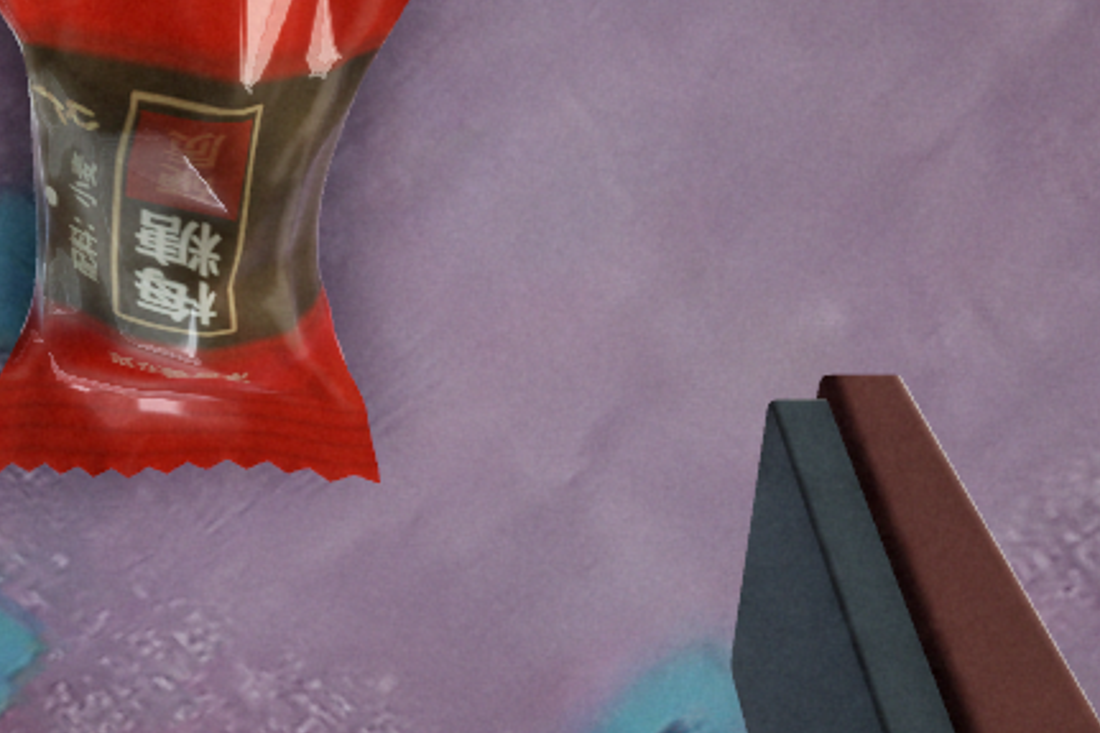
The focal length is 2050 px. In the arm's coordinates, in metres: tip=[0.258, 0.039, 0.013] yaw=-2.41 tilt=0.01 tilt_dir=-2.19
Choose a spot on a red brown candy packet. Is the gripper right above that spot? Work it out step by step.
Red brown candy packet: pixel (192, 121)
Where the gripper would land: (315, 46)
Error right in the image ≈ -0.010 m
Error up in the image ≈ -0.002 m
Image right, in the arm's axes = (cos(yaw), sin(yaw)) = (cos(-2.41), sin(-2.41)) = (-0.744, -0.668)
Image up, in the arm's axes = (-sin(yaw), cos(yaw)) = (0.668, -0.744)
Move = error right × image right + error up × image up = -0.010 × (-0.744, -0.668) + (-0.002) × (0.668, -0.744) = (0.006, 0.008) m
New position = tip + move = (0.258, 0.039) + (0.006, 0.008) = (0.264, 0.047) m
Length of the move = √(0.006² + 0.008²) = 0.010 m
Lined up (within 0.02 m)? 0.010 < 0.02, so yes
